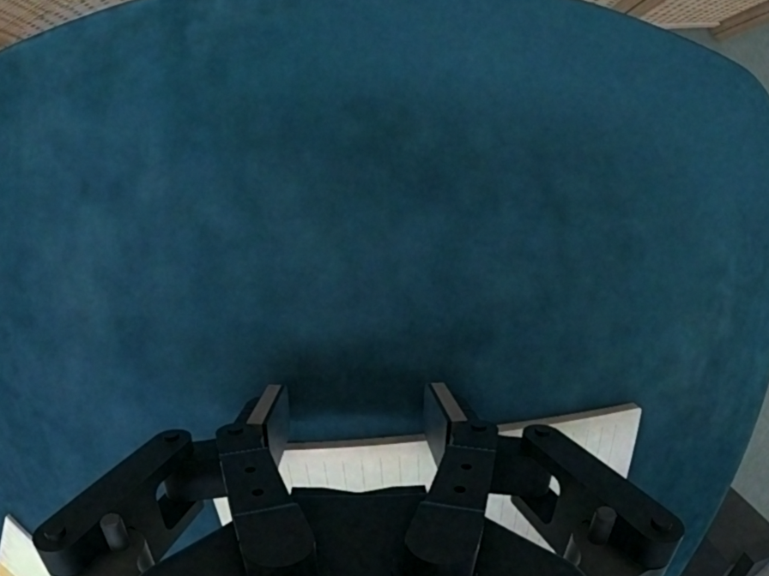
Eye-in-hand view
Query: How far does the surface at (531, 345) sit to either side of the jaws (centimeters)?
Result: right 7.2
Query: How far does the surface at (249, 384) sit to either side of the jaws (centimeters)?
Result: left 4.5
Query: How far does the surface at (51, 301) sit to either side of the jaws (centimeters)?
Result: left 14.9
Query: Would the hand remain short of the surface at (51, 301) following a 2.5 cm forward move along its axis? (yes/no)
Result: no
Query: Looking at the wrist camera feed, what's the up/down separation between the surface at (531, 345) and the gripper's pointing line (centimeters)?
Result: up 2.4
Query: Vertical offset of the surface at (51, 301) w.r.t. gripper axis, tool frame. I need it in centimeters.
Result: up 4.3
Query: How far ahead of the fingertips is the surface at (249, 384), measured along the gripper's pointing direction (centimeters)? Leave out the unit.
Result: 1.2
